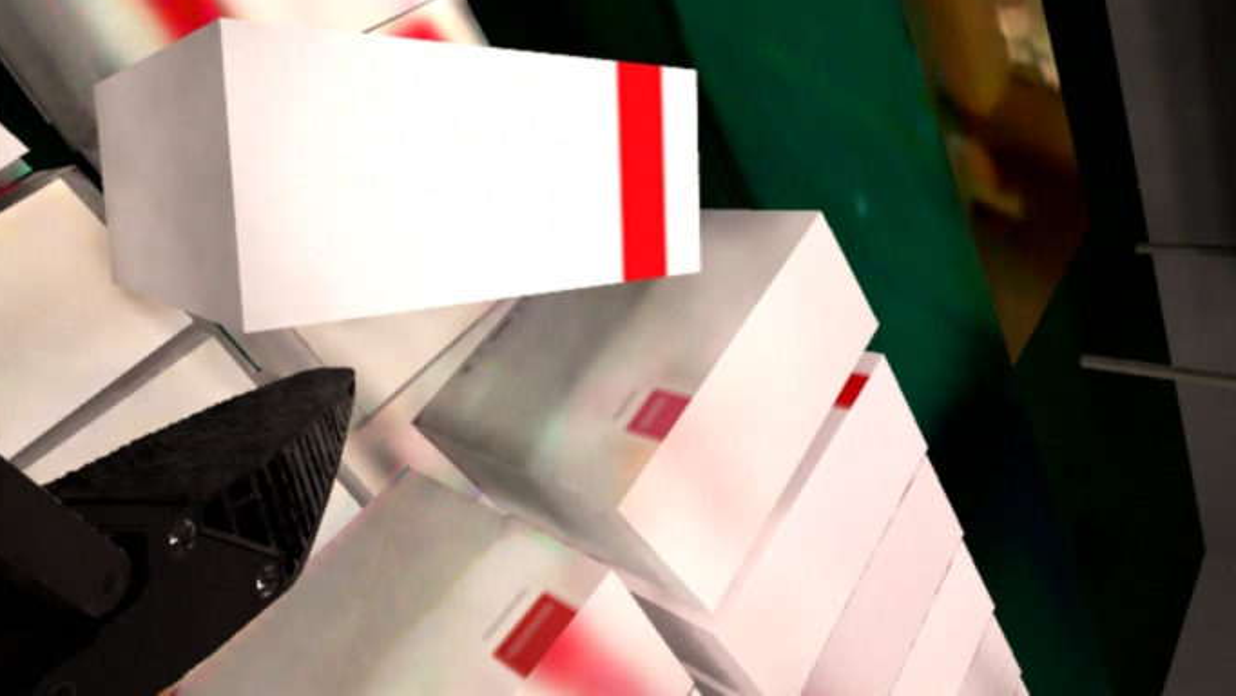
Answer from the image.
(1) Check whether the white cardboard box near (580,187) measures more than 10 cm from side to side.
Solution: no
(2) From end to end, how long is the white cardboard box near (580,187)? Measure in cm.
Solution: 17.1
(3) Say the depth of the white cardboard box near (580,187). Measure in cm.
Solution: 21.9
